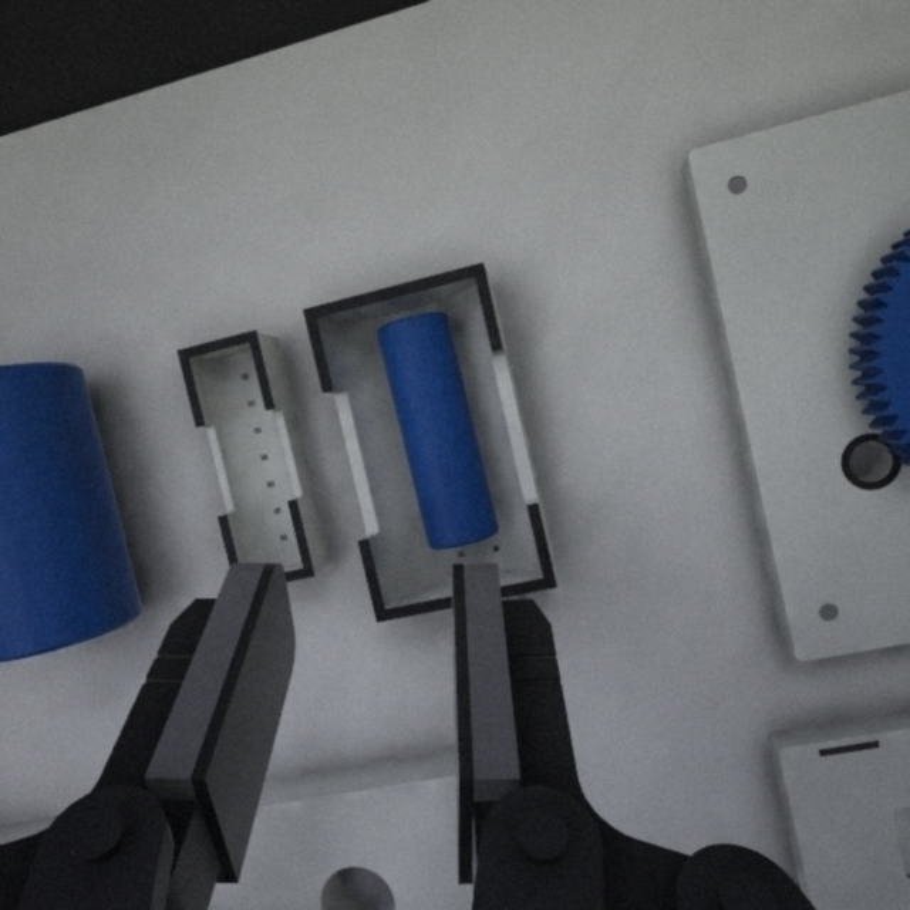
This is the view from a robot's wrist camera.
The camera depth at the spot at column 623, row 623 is 6.6 in.
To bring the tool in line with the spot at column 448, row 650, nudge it right.
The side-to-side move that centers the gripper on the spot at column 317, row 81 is 0.7 in to the left.
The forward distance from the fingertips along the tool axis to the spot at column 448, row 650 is 1.7 in.
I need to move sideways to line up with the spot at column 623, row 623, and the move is 2.0 in to the right.
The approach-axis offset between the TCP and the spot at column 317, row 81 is 4.4 in.
